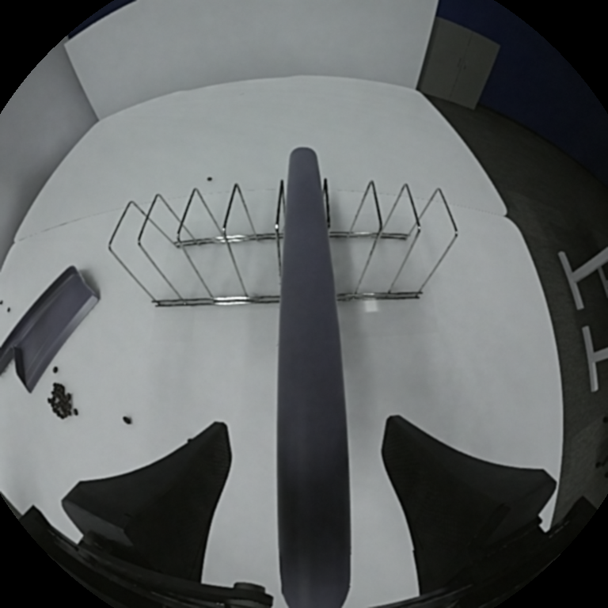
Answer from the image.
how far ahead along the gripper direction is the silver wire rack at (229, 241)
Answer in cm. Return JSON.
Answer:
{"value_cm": 20.4}
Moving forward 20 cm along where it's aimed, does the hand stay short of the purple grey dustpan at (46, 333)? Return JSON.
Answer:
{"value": false}
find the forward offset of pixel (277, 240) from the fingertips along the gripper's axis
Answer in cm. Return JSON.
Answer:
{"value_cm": 9.5}
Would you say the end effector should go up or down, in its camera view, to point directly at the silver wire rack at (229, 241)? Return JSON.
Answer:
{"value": "up"}
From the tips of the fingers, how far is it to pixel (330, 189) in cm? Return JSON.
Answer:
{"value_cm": 31.8}
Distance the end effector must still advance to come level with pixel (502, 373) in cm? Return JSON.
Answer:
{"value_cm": 12.7}
